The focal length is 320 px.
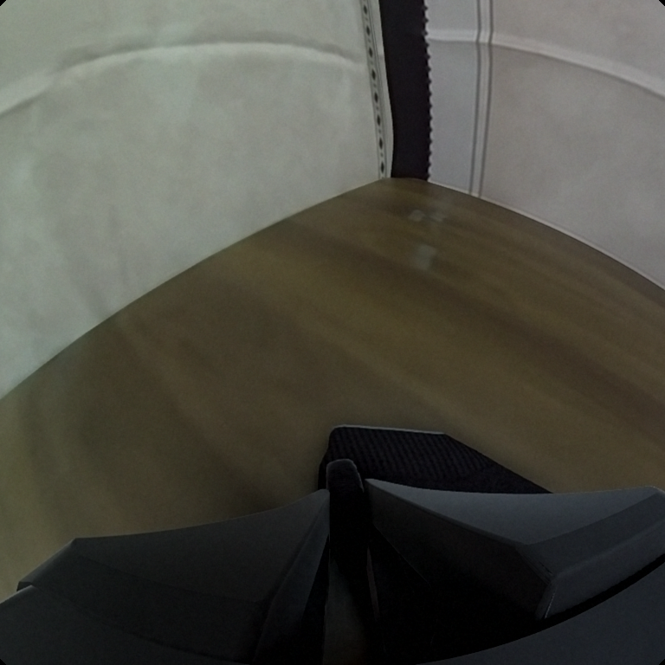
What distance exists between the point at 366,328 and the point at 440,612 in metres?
0.130

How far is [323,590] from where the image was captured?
0.056 metres

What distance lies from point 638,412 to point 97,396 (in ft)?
0.859

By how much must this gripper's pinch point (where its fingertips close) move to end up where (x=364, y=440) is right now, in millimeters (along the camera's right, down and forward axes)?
(7, -15, 16)

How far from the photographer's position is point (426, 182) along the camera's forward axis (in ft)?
1.031

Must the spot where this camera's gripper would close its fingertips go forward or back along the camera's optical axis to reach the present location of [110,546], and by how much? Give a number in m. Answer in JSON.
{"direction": "back", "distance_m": 0.065}

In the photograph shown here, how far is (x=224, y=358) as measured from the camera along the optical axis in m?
0.136

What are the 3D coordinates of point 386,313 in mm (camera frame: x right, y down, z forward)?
(27, -9, 157)

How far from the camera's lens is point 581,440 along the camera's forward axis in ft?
0.330

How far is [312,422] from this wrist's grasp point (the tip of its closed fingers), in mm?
37

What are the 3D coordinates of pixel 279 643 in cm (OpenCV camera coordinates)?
(-0.4, 2.3, 1.5)

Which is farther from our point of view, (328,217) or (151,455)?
(328,217)

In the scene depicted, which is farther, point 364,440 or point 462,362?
point 462,362

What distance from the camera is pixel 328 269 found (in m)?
0.185

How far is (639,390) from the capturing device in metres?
0.114

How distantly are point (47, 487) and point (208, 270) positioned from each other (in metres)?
0.151

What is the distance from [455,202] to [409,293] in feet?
0.542

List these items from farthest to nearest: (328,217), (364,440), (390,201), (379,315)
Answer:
(390,201) > (328,217) > (379,315) > (364,440)

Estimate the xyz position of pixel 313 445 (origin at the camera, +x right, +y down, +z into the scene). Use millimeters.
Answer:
(-7, 39, 107)

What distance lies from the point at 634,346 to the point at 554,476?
12.2 centimetres

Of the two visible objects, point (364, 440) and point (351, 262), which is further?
point (351, 262)

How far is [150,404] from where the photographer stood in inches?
4.61

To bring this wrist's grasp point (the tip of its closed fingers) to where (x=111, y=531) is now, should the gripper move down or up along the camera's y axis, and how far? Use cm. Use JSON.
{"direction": "down", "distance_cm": 1.9}

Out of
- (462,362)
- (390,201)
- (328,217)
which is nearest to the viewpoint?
(462,362)

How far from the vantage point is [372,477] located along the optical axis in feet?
0.292

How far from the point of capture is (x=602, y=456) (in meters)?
0.093

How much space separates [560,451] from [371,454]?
3.10 inches
